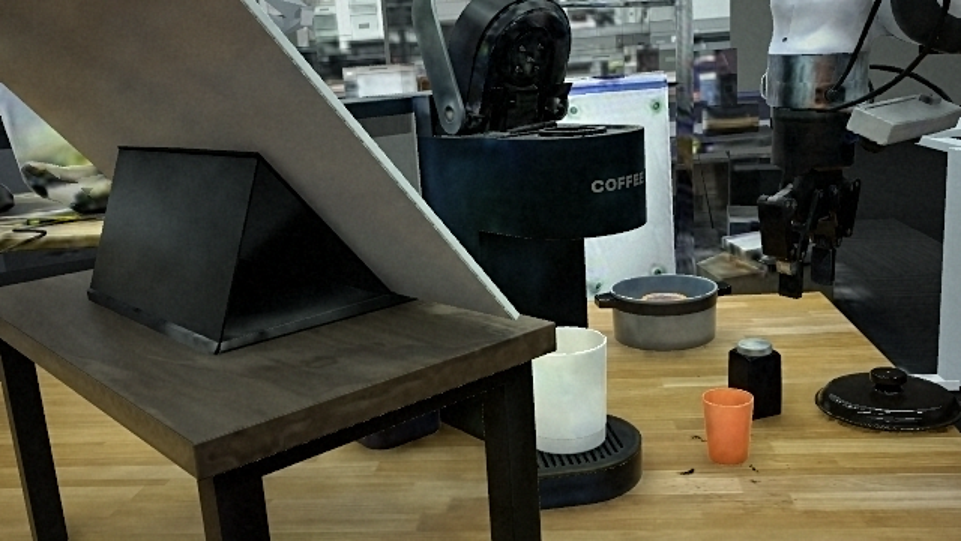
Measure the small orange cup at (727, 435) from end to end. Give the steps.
Physical span ≈ 6.4 cm
Edges: (727, 387), (727, 464)
Span in the image = 464 - 387 = 77 px
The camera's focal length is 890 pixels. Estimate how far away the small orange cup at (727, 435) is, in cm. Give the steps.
Distance from the camera = focal length * physical span / span in the image = 890 * 6.4 / 77 = 74.0 cm
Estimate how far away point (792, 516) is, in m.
0.641
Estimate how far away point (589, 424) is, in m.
0.694
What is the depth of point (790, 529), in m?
0.623
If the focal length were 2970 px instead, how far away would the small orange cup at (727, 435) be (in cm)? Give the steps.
Distance from the camera = focal length * physical span / span in the image = 2970 * 6.4 / 77 = 246.9 cm
